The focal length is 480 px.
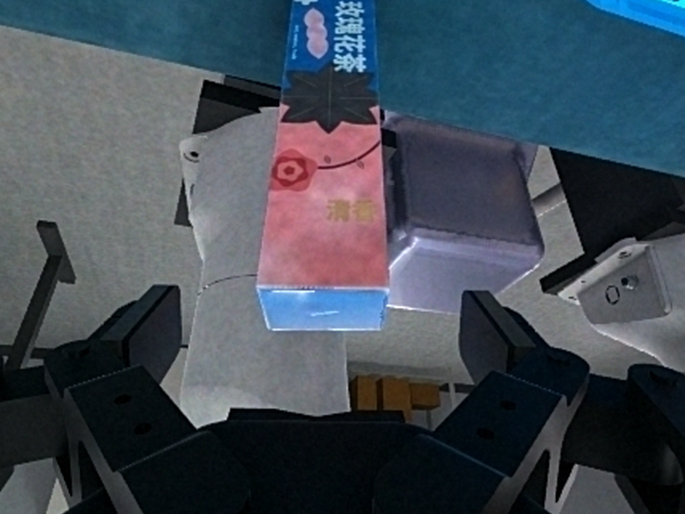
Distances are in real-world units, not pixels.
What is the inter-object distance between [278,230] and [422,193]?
1.281 ft

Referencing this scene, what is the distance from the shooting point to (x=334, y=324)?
22.0cm

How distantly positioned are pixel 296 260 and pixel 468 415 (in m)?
0.121

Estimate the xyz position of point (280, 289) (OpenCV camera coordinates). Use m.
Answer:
(-0.025, 0.011, 0.187)

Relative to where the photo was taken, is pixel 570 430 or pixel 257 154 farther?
pixel 257 154

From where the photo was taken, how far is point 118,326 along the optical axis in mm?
115

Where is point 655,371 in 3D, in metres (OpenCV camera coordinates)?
(0.061, 0.021, 0.100)

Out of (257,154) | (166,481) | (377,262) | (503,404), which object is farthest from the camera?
(257,154)

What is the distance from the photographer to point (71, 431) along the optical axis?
84mm

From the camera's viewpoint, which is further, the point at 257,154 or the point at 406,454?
the point at 257,154

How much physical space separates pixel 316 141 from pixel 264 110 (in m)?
0.166

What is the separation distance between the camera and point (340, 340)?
1.107 ft

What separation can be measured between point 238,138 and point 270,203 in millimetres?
187

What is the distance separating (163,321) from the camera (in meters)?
0.132

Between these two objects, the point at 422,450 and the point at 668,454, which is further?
the point at 668,454

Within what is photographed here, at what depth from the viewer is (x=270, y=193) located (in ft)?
0.678

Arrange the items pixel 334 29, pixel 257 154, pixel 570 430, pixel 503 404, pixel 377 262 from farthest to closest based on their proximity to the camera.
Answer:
pixel 257 154 → pixel 334 29 → pixel 377 262 → pixel 570 430 → pixel 503 404

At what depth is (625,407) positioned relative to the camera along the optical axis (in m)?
0.099

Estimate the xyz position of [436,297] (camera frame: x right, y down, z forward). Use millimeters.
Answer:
(127, 48, 670)

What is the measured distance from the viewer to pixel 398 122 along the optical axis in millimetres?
605

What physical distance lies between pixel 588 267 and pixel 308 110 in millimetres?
510

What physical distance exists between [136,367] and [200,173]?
30.9 centimetres

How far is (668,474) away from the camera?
100 mm
